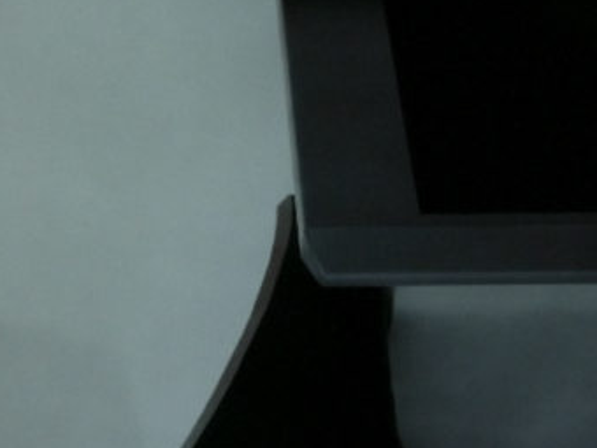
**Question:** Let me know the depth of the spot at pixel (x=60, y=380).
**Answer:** 18.0 in

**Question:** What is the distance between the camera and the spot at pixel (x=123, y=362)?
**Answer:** 17.8 in

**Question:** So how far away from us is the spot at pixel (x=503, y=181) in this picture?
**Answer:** 3.7 in

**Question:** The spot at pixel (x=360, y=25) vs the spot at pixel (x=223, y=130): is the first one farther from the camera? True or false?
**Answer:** False

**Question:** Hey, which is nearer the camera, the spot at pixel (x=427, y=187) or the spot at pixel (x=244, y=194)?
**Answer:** The spot at pixel (x=427, y=187)

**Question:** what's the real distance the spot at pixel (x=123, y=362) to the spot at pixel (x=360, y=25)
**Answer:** 14.1 in

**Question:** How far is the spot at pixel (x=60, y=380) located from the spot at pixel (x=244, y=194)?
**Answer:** 3.8 in

